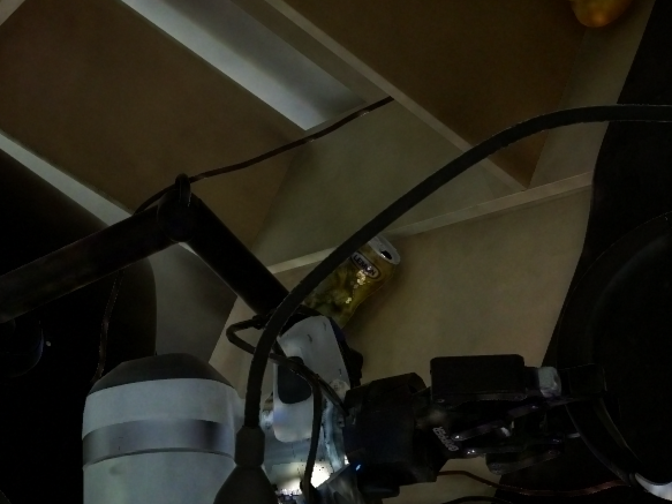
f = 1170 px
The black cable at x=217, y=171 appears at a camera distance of 1139mm.
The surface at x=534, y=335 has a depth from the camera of 1025mm.
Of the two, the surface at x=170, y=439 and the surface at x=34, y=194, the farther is the surface at x=34, y=194.
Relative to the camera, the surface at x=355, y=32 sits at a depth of 1047mm.
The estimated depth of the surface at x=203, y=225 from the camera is 1129mm.
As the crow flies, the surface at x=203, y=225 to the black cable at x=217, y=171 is 55mm.
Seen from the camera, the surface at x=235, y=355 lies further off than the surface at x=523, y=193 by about 392mm.
